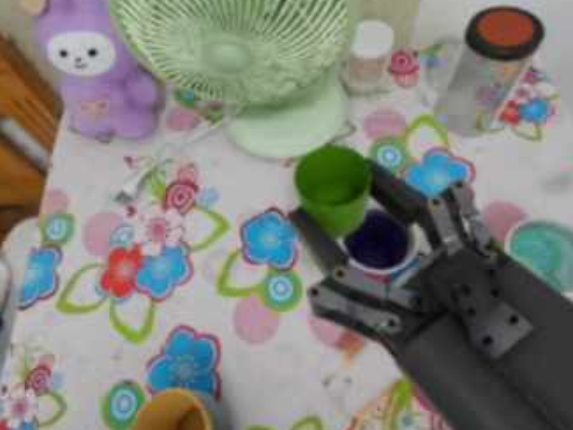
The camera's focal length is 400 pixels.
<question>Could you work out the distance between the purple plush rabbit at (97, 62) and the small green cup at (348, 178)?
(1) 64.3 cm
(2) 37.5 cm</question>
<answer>(2)</answer>
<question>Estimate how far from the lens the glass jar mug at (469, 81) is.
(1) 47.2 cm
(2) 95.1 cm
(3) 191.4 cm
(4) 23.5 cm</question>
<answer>(1)</answer>
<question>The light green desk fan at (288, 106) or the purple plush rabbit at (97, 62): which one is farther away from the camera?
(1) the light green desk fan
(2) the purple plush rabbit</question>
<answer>(1)</answer>
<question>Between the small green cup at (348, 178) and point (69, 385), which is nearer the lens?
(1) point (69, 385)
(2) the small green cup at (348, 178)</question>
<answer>(2)</answer>
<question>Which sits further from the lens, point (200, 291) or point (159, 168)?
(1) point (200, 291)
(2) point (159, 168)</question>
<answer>(2)</answer>
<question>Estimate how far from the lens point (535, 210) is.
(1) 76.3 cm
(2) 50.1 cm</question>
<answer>(2)</answer>
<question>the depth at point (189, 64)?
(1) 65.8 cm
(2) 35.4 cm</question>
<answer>(2)</answer>
